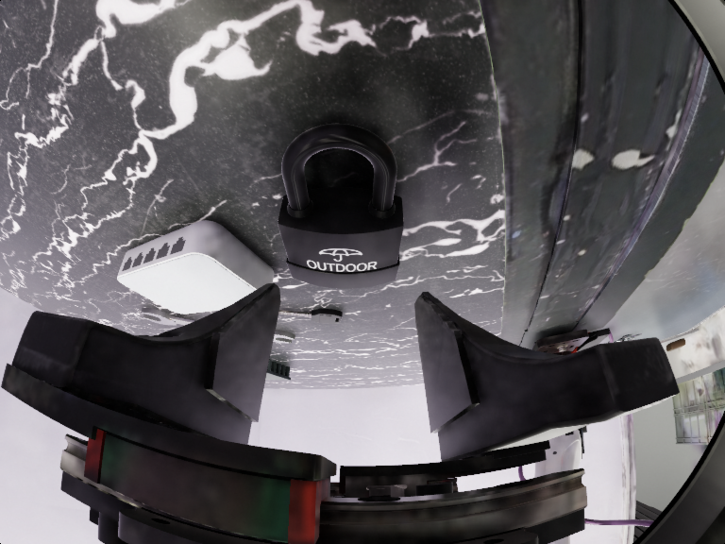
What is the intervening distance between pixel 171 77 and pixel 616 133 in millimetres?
184

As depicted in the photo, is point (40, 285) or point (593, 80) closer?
point (593, 80)

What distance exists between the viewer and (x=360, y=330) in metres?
0.319

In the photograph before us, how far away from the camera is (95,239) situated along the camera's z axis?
0.168m

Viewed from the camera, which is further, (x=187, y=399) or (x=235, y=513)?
(x=187, y=399)

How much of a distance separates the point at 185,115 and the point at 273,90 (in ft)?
0.126

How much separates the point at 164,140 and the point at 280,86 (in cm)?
5.9

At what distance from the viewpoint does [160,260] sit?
0.152m

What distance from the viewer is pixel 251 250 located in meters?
0.185

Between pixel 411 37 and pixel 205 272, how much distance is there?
0.152 m

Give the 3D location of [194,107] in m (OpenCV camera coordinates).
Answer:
(-0.063, -0.062, 0.094)

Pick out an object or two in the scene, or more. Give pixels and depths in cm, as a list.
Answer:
- white rectangular box (178,278): 16.8 cm
- black padlock (346,238): 12.5 cm
- key (332,318): 27.2 cm

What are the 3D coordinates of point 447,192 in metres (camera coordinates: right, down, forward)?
(0.040, -0.037, 0.138)

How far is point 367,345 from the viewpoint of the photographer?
372 mm

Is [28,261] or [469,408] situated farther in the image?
[28,261]

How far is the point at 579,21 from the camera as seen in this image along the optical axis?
62 millimetres

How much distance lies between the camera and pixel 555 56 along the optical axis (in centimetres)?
7.7

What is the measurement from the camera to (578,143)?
0.107 m
